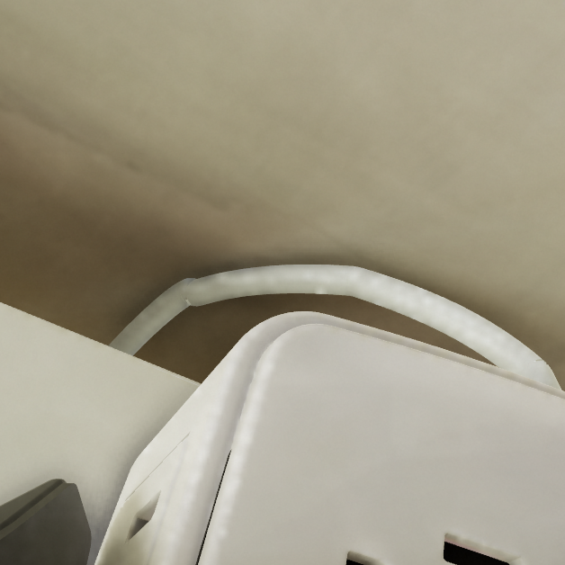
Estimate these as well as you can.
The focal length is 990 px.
How far into the scene is pixel (509, 482), counting from the camera?
=> 10.5 centimetres
From where this photo was taken, how far away is pixel (361, 501)?
=> 9.7 centimetres
Of pixel (420, 305) and pixel (388, 554), which is a longer way from the camera?
=> Pixel (420, 305)
So how far is pixel (299, 410) from pixel (388, 554)?
=> 1.6 centimetres
Is pixel (287, 538) out past 13 centimetres from the camera?
=> No
